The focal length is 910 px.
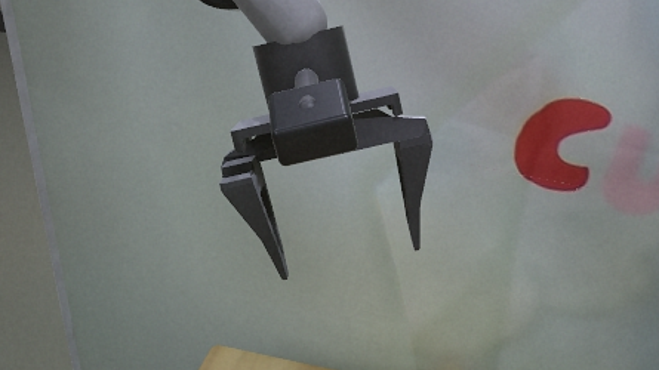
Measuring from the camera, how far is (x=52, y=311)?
7.485 ft

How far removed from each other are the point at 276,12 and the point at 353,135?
0.10 metres

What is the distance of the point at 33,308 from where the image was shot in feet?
7.51

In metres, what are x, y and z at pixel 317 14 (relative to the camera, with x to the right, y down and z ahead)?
(-0.007, -0.100, 0.529)

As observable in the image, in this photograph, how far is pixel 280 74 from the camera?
0.54m

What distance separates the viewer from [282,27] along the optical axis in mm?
523

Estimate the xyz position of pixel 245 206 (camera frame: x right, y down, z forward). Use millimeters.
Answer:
(-50, 13, 544)

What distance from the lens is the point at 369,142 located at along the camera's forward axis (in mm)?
533

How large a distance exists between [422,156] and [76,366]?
0.88 m

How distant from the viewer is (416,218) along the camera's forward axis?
0.56 metres

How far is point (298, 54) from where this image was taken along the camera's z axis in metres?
0.53

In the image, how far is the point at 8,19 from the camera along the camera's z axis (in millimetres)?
983

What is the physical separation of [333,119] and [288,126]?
23 millimetres

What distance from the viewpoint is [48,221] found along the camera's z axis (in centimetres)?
112.9

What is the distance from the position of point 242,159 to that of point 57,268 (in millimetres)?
673

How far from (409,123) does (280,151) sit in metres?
0.10

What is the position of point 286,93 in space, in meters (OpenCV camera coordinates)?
(-0.023, -0.048, 0.482)
